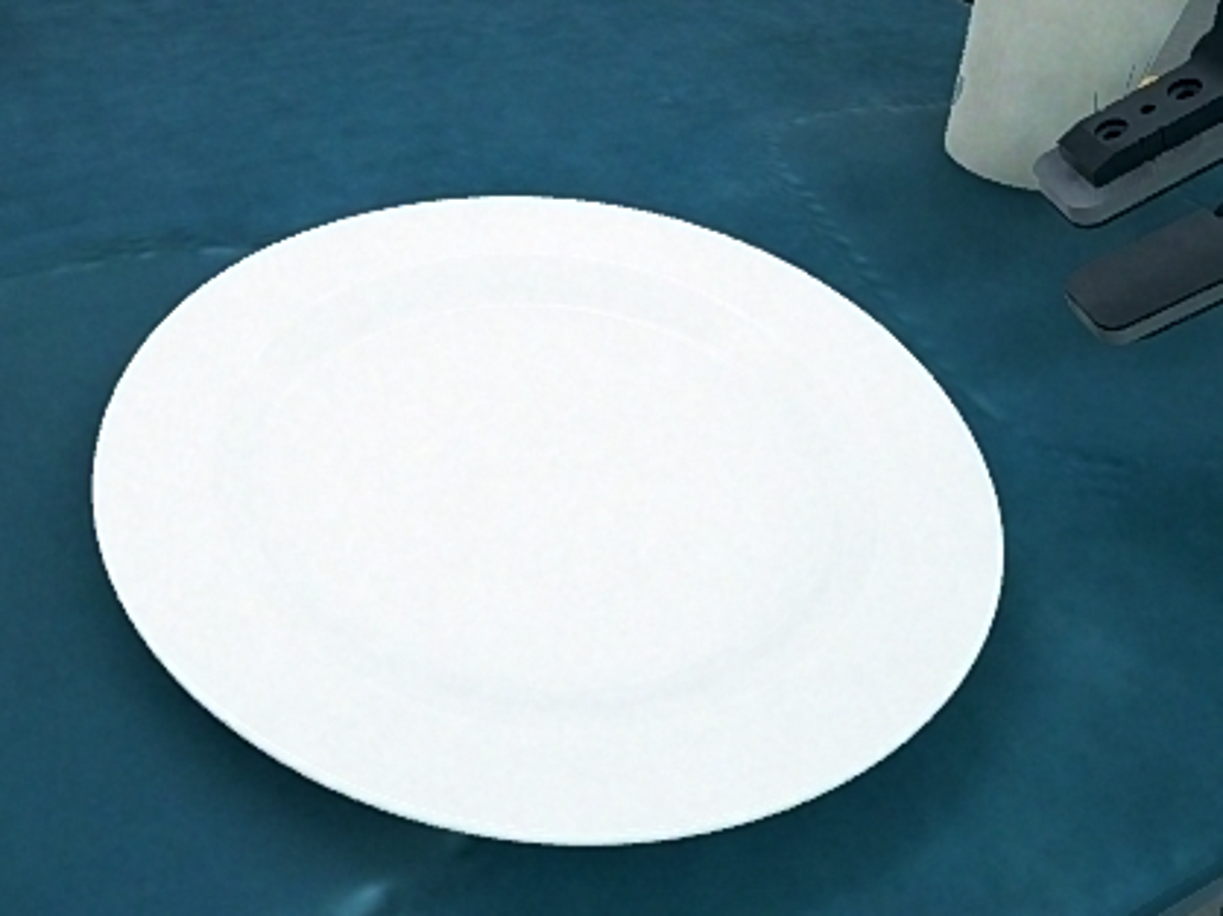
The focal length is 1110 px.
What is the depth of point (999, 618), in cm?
24.9
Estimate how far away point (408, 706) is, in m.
0.205
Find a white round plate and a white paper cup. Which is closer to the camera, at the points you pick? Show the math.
White round plate: pixel (542, 496), depth: about 26.4 cm
White paper cup: pixel (1031, 33), depth: about 37.3 cm
Depths: 26.4 < 37.3
Closer: white round plate
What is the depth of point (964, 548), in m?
0.239
